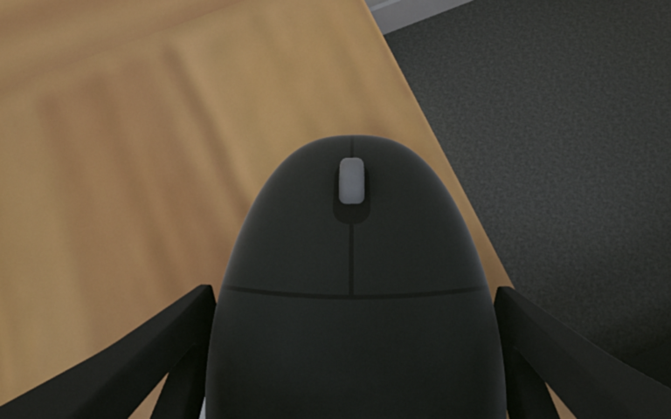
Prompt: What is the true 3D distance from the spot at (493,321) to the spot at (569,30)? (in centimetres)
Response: about 121.1 cm

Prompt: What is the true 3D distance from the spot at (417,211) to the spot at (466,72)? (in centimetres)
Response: about 104.8 cm

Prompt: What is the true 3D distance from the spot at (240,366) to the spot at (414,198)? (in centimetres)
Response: about 5.4 cm

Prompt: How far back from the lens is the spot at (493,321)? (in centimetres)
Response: about 9.2 cm

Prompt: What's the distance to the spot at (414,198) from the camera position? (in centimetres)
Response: about 10.0 cm

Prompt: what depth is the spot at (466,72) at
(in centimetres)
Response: about 103.6 cm

